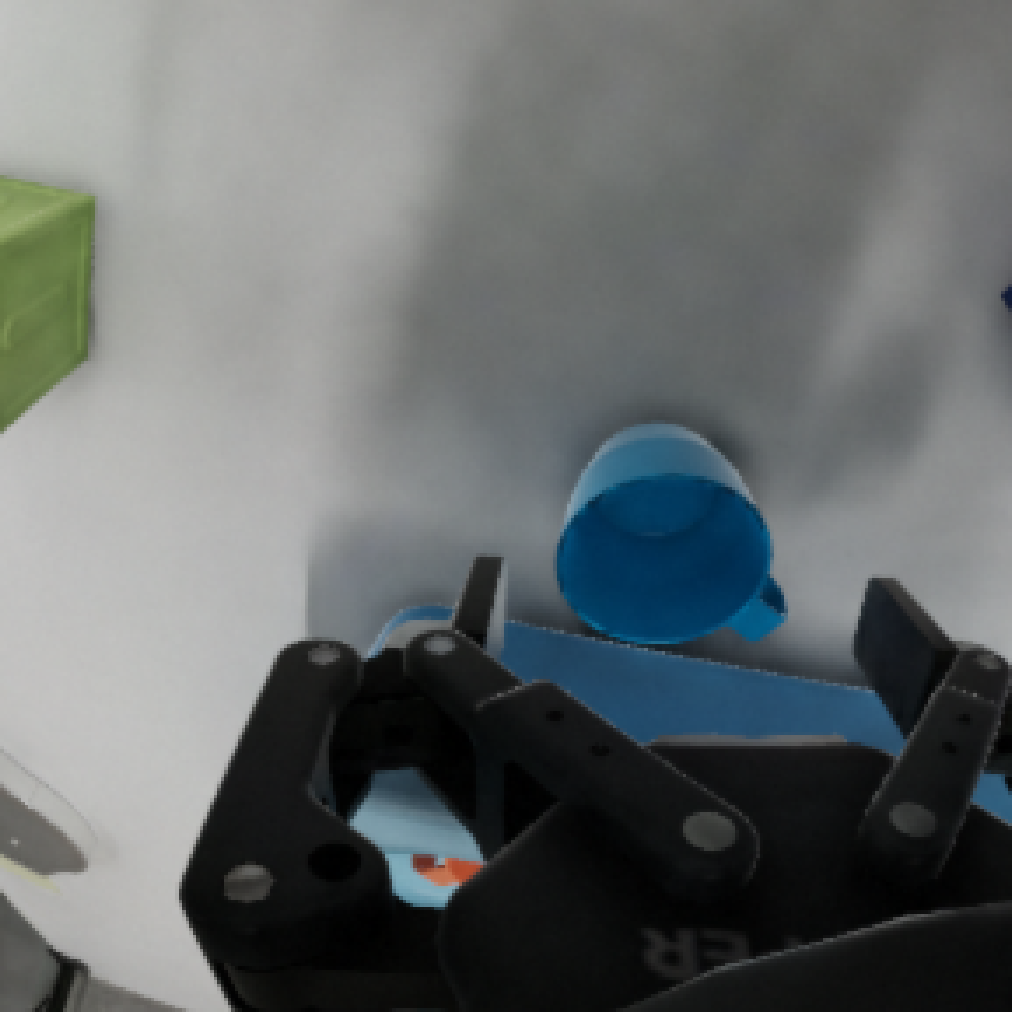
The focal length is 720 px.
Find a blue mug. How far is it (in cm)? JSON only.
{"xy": [695, 565], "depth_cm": 21.0}
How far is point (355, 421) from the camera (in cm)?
20.1
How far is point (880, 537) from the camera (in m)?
0.224
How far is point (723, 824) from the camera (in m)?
0.073
